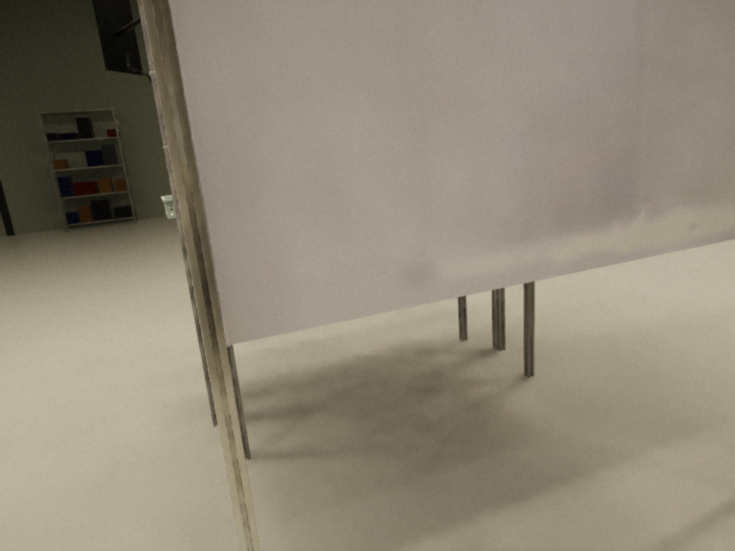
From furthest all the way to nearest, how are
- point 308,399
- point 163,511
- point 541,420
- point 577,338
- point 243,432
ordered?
1. point 577,338
2. point 308,399
3. point 541,420
4. point 243,432
5. point 163,511

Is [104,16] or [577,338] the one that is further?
[577,338]

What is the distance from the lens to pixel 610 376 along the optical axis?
197.6cm

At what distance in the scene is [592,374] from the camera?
200.3 cm

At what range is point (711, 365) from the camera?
6.532ft

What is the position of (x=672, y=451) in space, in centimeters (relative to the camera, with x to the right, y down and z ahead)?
(90.8, 52.3, 150.4)

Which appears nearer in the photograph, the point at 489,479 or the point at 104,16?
the point at 489,479

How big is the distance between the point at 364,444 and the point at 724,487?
101.5 centimetres

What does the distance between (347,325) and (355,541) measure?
156.0 centimetres

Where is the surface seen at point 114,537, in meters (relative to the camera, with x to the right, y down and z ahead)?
(-0.676, 0.699, 1.348)

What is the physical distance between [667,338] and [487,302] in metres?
0.946

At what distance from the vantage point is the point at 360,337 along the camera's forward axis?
259.1cm

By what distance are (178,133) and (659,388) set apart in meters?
1.885

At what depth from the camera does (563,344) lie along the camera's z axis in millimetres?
2297

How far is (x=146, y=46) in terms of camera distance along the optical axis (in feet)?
5.008

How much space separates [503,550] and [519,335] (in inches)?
53.64

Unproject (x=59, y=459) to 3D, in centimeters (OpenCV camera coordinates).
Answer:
(-105.3, 63.1, 172.8)

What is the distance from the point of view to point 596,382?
76.41 inches

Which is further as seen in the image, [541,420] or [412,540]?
[541,420]

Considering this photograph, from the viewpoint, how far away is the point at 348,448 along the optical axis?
1654 mm

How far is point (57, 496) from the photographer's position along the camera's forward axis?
5.027ft

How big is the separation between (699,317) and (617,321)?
389 millimetres

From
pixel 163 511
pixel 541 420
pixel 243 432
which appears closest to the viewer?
pixel 163 511
